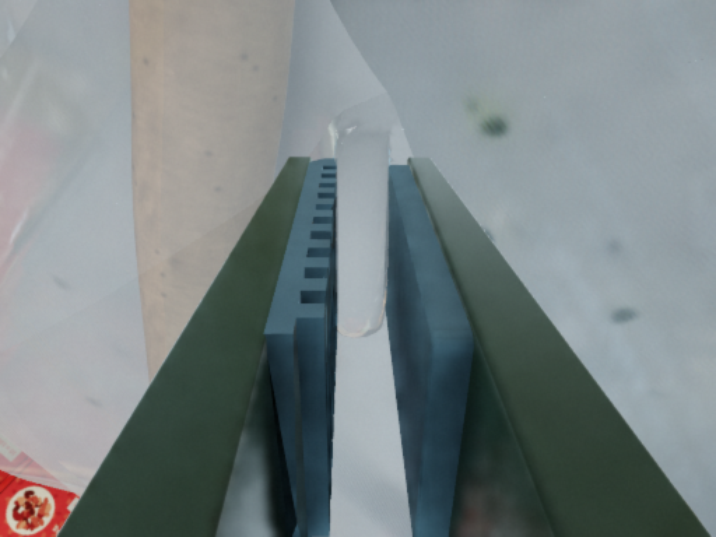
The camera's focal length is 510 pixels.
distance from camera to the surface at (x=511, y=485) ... 2.7 centimeters
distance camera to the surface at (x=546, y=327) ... 3.5 centimeters
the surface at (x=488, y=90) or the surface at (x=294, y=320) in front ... The surface at (x=294, y=320)
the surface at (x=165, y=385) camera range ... 3.0 centimeters
